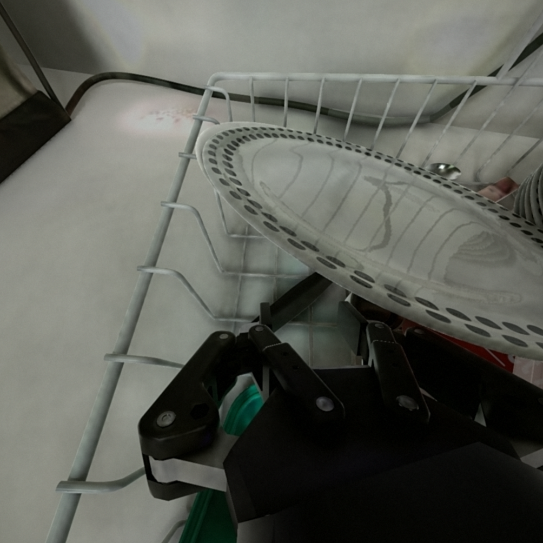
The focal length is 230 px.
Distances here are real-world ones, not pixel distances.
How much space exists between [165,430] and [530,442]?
0.113 metres

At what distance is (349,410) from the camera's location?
74 mm

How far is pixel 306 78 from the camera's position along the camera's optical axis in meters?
0.213

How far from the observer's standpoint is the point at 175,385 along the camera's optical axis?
81mm

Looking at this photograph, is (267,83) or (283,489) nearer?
(283,489)

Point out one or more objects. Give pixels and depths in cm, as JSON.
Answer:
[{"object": "white wire dish rack", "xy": [117, 362], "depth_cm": 10.0}, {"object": "white plates", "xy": [350, 234], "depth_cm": 12.2}]

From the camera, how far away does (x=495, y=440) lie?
0.215ft

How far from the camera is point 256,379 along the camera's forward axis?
115 millimetres

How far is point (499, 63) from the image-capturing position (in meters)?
0.271

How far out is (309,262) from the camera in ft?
0.244

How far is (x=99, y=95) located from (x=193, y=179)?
27.2cm

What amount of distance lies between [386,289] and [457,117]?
1.313 feet

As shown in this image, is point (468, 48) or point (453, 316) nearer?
point (453, 316)

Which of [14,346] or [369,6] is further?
[369,6]

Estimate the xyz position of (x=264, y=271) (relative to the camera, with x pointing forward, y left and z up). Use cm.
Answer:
(22.8, 0.8, -0.1)

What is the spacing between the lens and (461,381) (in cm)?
10.0

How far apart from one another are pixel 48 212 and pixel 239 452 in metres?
0.346

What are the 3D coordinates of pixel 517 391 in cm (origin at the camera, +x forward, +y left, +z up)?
(8.0, -8.6, -4.2)
